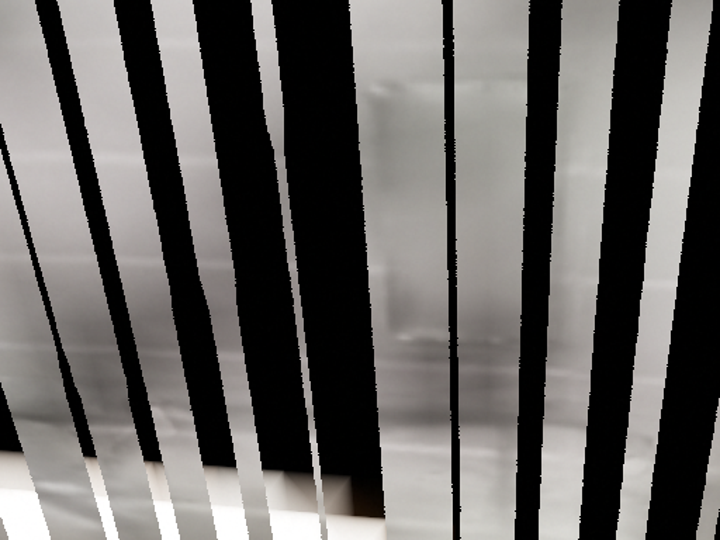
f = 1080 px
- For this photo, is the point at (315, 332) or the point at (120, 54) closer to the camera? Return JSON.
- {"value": "point at (120, 54)"}
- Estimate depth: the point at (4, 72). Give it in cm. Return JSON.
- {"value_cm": 40.5}
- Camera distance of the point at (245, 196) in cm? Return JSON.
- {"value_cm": 41.9}
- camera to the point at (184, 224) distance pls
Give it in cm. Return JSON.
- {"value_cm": 43.1}
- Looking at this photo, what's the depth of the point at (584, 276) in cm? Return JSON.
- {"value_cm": 41.5}
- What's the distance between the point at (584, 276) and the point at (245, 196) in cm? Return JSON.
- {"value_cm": 13.5}
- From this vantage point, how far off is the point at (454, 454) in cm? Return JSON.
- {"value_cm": 47.9}
